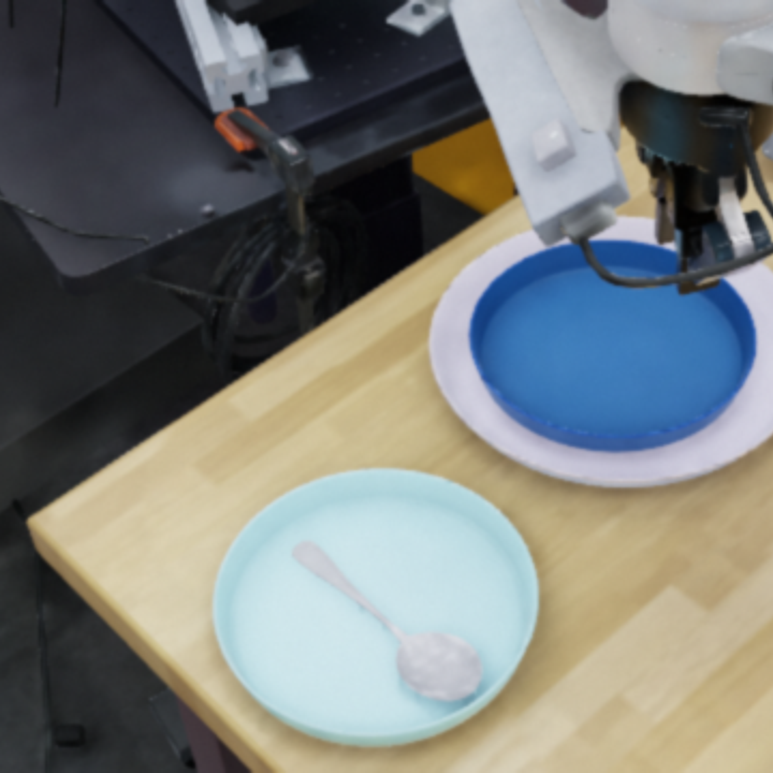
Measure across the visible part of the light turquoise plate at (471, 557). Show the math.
Physical span ≈ 18.6 cm
Edges: (212, 607), (538, 607)
Span in pixels = 538 − 212 = 326 px
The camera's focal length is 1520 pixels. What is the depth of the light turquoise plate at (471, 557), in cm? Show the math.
Depth = focal length × physical span / span in pixels = 1520 × 18.6 / 326 = 86.7 cm
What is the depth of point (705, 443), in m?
0.942
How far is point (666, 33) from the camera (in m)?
0.612
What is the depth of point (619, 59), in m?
0.652
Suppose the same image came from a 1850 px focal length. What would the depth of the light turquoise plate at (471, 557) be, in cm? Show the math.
Depth = focal length × physical span / span in pixels = 1850 × 18.6 / 326 = 105.6 cm
